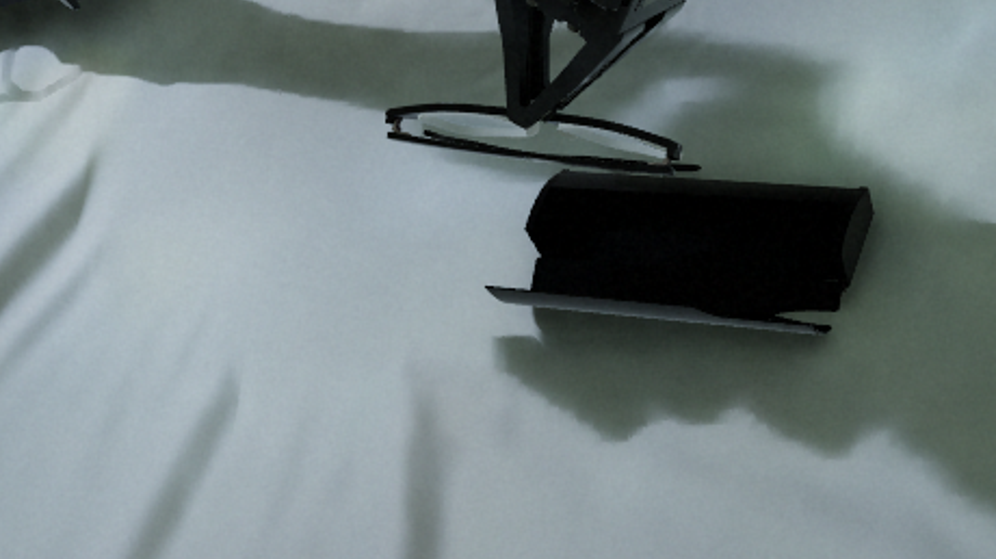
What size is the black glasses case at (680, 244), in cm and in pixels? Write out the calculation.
Actual size ~ 16.6 cm
Opposite edges: (526, 229), (857, 262)
Apparent size = sqrt((857 - 526)**2 + (262 - 229)**2) = 333 px
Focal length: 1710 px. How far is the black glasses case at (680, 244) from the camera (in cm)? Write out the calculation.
Depth = focal length * actual size / apparent size = 1710 * 16.6 / 333 = 85.2 cm
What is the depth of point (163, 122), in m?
1.04
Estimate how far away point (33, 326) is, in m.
0.93
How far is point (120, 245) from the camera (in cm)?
96.9
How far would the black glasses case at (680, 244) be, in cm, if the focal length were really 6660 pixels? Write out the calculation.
Depth = focal length * actual size / apparent size = 6660 * 16.6 / 333 = 332.0 cm
